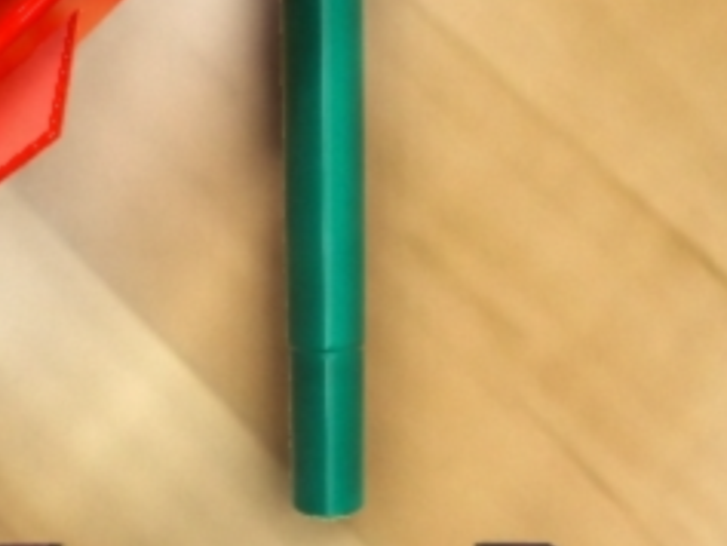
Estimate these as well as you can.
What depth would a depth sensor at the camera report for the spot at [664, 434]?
About 19.3 cm
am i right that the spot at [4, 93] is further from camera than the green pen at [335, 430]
No
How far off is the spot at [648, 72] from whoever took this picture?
About 19.1 cm
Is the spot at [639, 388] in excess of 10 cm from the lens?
Yes
